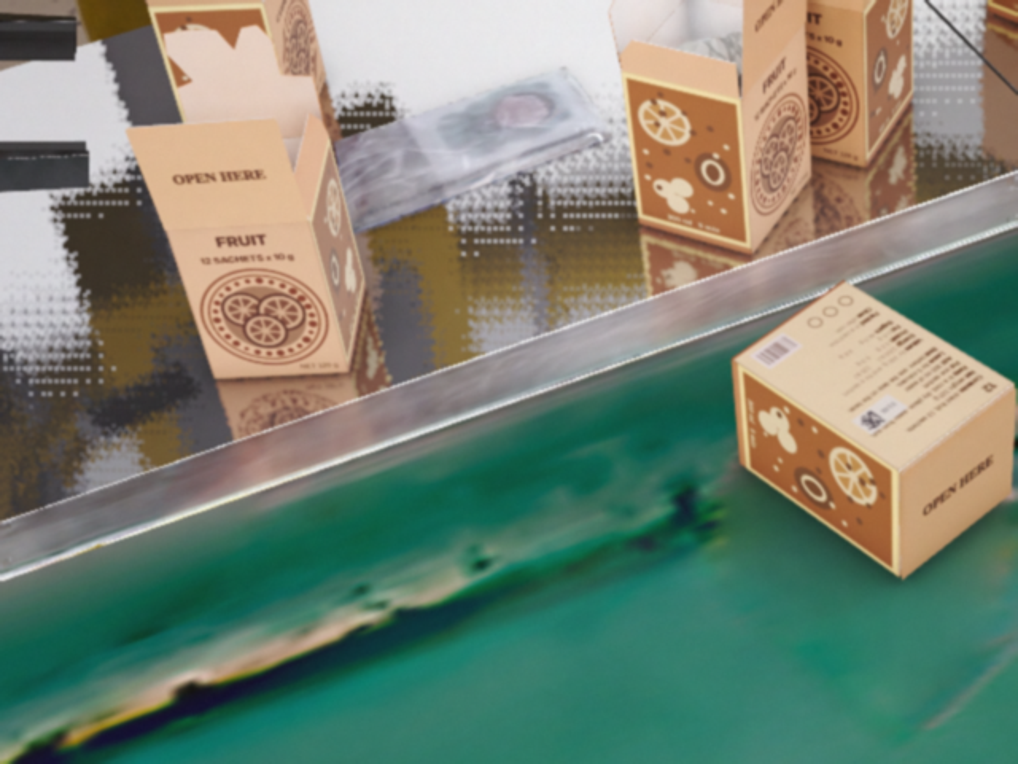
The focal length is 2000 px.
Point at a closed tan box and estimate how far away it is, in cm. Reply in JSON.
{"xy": [859, 389], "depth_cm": 88.4}
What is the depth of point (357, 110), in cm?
121.5
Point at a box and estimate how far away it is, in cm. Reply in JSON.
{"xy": [221, 174], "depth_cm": 95.0}
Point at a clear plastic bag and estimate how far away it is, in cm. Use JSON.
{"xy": [419, 147], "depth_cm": 116.9}
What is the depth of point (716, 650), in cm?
88.2
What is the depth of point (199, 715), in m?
0.895
